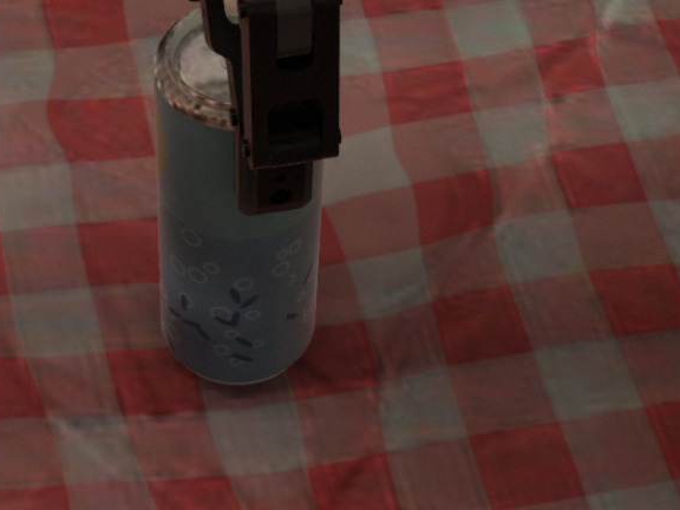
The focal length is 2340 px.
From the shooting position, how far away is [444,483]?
31.07 inches

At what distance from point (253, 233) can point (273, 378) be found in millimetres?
92

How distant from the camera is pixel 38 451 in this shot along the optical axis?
79.2cm

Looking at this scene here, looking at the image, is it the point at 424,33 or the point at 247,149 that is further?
the point at 424,33

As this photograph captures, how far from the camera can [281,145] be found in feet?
2.083

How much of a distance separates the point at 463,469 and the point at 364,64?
0.192 m

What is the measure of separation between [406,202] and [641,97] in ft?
0.353

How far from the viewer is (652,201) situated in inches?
34.35

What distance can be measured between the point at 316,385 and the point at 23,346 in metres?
0.104

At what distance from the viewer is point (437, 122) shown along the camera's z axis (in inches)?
35.22

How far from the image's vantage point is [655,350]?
828 mm

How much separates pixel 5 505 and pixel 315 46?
0.240 meters

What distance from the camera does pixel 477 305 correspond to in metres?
0.838

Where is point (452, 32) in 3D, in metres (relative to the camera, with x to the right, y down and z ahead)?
(0.045, -0.088, 0.926)

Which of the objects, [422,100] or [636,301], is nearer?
[636,301]

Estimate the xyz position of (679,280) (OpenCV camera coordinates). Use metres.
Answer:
(0.123, 0.009, 0.849)

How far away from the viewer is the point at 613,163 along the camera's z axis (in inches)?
34.80

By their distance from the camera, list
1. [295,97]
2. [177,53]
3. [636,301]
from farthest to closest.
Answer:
[636,301] > [177,53] > [295,97]

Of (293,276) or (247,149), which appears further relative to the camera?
(293,276)

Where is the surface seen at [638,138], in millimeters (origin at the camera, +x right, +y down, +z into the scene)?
(113, -44, 892)

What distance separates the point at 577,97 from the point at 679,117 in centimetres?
4.0

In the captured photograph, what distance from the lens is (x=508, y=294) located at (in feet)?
2.763

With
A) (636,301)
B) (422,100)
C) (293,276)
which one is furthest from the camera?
(422,100)
